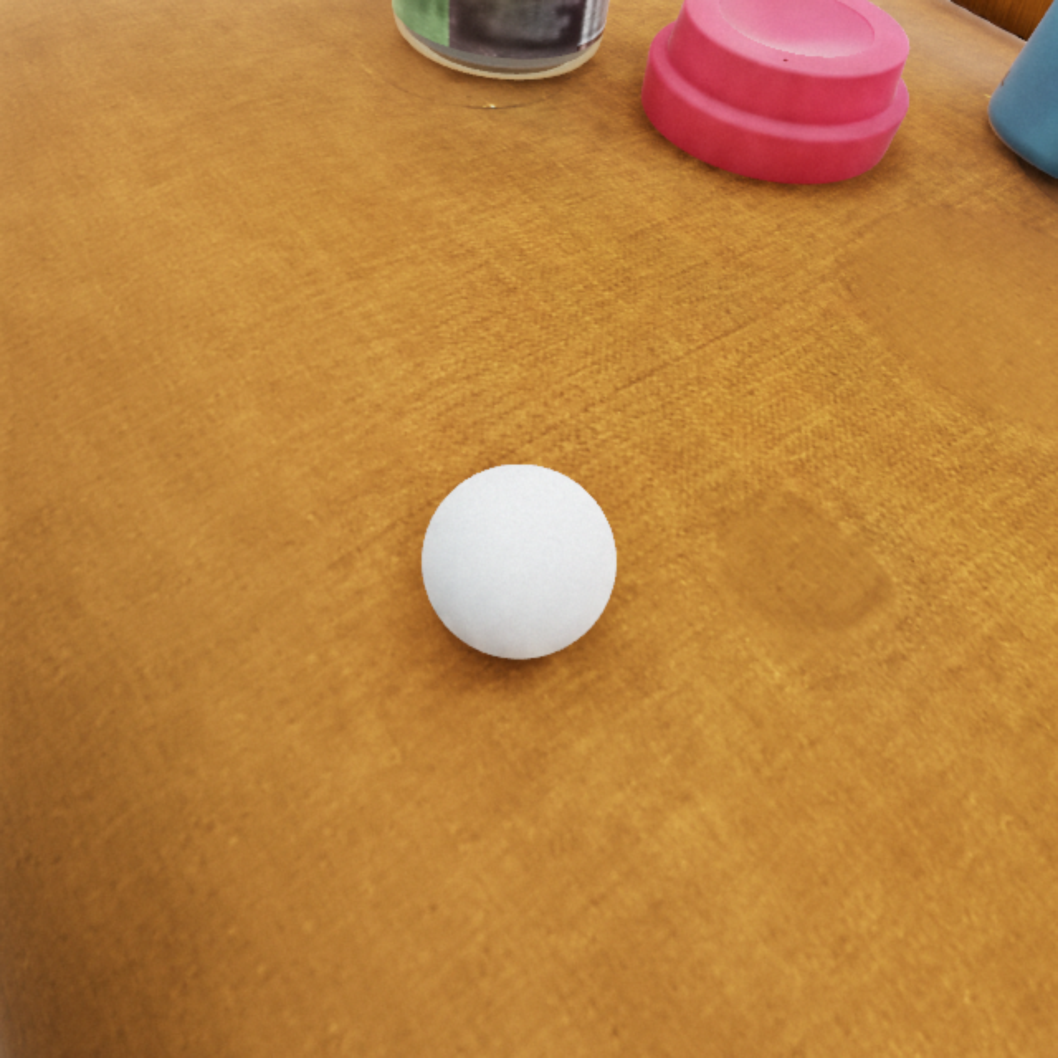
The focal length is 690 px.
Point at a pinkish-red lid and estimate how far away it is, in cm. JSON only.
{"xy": [794, 108], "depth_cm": 22.2}
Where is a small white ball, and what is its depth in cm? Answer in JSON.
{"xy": [506, 599], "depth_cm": 11.5}
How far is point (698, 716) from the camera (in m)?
0.137
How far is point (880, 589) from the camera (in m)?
0.155
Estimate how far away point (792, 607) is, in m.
0.150
